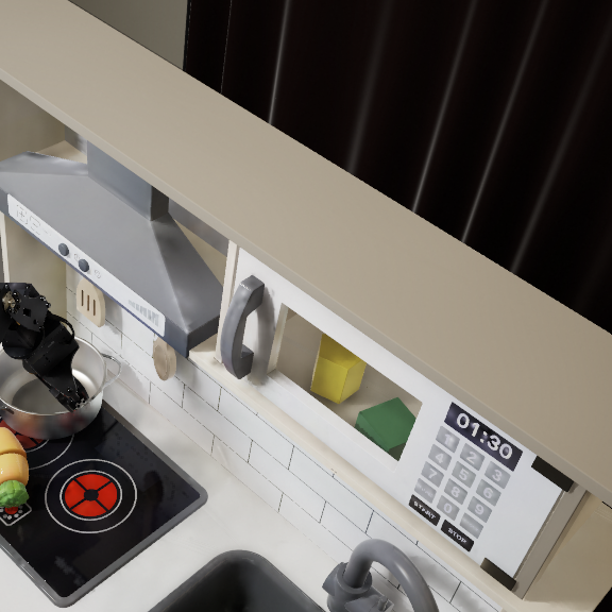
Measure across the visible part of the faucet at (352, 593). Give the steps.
Real size: about 5.0 cm
Edges: (327, 575), (371, 608)
Size in the image = sqrt((371 - 327)^2 + (608 - 575)^2) = 55 px
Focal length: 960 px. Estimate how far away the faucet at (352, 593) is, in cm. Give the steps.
Distance = focal length * real size / size in the image = 960 * 5.0 / 55 = 87.3 cm
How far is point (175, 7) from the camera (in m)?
2.598
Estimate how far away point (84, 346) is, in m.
1.045
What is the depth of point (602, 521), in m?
0.694
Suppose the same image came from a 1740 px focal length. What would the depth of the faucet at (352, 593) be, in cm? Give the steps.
Distance = focal length * real size / size in the image = 1740 * 5.0 / 55 = 158.2 cm
